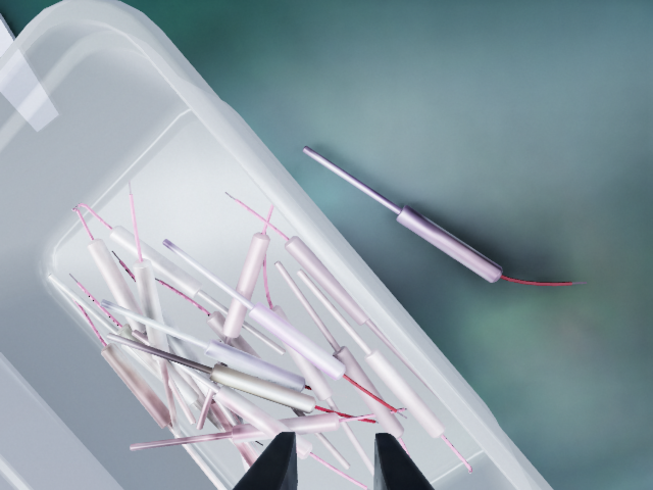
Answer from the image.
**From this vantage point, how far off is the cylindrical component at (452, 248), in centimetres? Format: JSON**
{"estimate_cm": 19}

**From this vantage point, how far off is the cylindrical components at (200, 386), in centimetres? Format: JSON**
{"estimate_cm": 21}

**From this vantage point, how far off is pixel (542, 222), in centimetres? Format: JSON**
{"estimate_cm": 19}

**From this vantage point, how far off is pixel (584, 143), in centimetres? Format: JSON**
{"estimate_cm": 18}

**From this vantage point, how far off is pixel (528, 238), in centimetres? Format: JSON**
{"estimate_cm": 19}

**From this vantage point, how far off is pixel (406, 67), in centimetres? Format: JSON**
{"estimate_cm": 18}

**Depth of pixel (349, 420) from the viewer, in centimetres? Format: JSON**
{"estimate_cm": 21}

